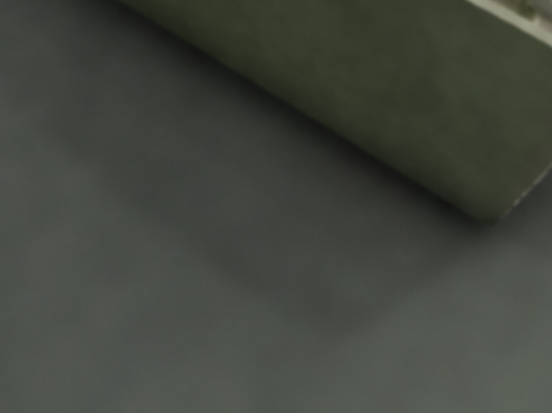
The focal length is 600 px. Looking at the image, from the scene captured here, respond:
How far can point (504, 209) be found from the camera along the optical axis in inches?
2.42

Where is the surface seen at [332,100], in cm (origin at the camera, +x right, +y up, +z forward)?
(0.6, 1.2, 6.7)

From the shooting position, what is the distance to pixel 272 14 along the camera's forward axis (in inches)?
2.47

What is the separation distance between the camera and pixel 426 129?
0.197ft

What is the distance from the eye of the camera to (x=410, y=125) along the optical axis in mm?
61

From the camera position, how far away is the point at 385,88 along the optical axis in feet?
0.196

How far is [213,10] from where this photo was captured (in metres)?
0.069

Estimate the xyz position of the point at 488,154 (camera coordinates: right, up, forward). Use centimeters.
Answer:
(2.1, 0.5, 5.7)

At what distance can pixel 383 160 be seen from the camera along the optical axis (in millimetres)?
69

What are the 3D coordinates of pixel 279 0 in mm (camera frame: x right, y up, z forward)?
(0, 21, 60)

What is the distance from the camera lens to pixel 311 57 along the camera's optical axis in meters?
0.064

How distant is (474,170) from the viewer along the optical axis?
6.0cm
